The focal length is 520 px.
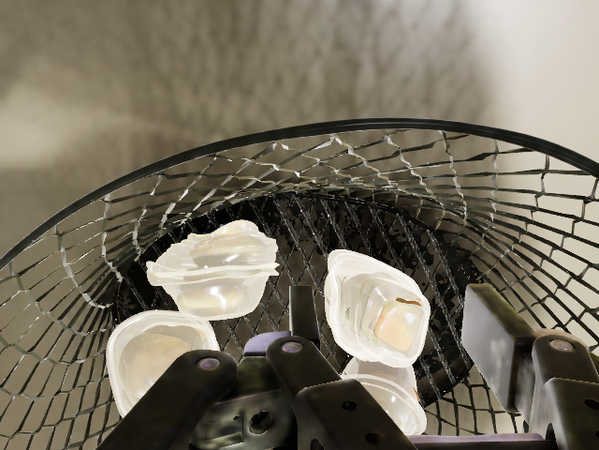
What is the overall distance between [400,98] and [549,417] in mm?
135

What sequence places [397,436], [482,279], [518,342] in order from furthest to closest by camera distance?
1. [482,279]
2. [518,342]
3. [397,436]

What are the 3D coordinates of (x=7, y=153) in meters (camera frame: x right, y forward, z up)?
(-0.114, 0.204, 0.028)

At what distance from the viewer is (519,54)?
0.20m

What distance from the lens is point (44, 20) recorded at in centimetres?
19.1

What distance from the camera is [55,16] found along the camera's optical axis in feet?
0.63

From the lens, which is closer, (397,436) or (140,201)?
(397,436)

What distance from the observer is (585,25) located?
19.7 centimetres

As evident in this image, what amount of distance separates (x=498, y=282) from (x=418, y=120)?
14.7cm

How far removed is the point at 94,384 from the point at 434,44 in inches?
7.95

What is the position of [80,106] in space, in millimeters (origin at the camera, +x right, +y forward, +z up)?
(-84, 200, 45)

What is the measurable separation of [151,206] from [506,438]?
90 millimetres

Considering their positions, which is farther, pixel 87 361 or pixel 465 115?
pixel 87 361

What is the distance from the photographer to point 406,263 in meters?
0.22

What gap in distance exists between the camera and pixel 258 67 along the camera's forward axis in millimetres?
198

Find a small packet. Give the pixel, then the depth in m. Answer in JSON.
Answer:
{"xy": [389, 321], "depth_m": 0.188}

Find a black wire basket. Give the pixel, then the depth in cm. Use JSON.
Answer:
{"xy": [213, 207], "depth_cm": 16.4}

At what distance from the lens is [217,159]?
4.13 inches

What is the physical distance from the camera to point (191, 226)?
208 mm
